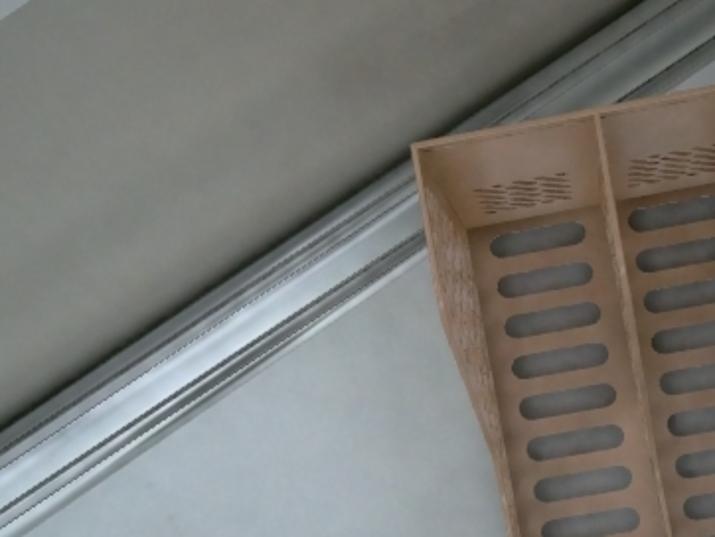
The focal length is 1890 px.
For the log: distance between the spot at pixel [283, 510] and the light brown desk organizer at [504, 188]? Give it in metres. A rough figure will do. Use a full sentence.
The distance from the spot at pixel [283, 510] to the light brown desk organizer at [504, 188] is 0.25 m.

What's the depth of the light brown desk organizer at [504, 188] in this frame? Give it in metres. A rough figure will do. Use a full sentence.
The camera sees the light brown desk organizer at [504, 188] at a depth of 0.98 m.

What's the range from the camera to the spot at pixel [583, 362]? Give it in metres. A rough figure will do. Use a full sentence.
In camera coordinates, the spot at pixel [583, 362] has a depth of 1.08 m.

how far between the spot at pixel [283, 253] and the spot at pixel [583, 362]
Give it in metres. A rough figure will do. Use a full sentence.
Between the spot at pixel [283, 253] and the spot at pixel [583, 362], the distance is 0.19 m.

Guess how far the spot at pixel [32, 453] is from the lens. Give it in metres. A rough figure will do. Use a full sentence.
The picture puts the spot at pixel [32, 453] at a depth of 1.13 m.

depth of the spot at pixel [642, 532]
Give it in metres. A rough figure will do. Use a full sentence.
From where the picture was taken, the spot at pixel [642, 532] is about 1.06 m away.

